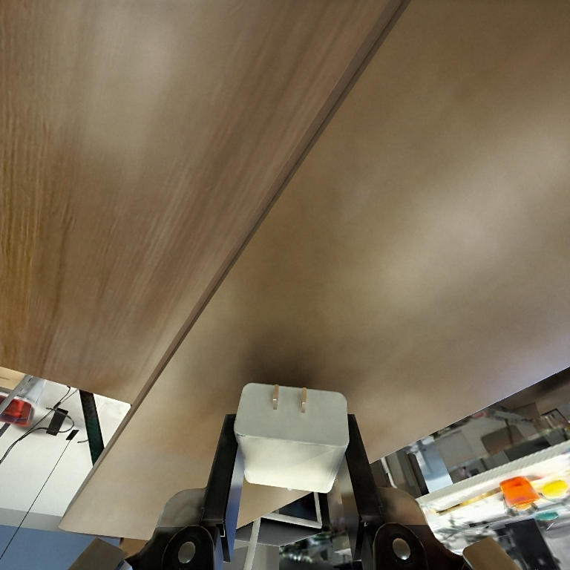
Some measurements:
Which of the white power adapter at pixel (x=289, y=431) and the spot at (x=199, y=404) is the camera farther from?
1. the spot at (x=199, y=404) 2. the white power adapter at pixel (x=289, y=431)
1.
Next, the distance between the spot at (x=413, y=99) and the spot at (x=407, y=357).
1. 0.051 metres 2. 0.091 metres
2.
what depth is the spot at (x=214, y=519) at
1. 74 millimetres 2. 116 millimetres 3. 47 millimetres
1.
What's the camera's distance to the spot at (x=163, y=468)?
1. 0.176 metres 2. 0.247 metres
1.
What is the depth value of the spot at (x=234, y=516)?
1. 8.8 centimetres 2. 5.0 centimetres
1.
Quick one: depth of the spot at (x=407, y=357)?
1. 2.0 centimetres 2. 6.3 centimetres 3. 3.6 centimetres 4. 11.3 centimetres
4.
